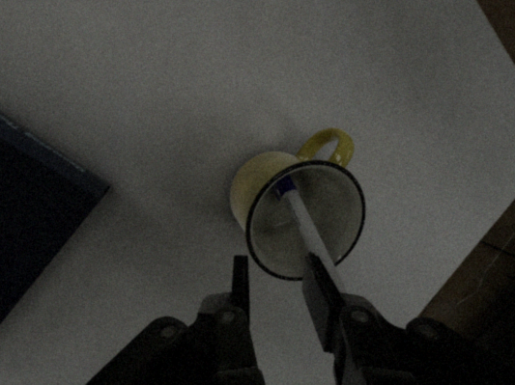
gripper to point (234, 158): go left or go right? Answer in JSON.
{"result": "left"}
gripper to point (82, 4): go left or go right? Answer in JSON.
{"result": "left"}
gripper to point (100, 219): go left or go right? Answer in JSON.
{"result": "left"}
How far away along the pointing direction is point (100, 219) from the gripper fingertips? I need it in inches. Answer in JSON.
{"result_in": 4.1}
